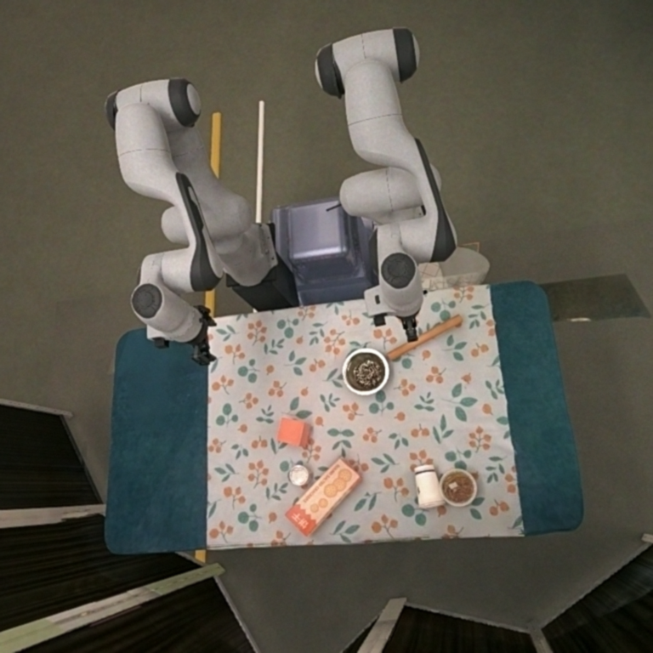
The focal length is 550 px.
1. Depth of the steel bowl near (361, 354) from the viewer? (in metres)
1.62
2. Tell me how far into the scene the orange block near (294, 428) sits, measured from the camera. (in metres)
1.56
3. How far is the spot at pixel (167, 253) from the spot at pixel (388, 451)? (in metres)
0.82
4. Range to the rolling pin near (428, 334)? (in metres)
1.60
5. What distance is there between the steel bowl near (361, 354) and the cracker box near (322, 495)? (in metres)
0.41
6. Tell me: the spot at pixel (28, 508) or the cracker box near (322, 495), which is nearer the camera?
cracker box near (322, 495)
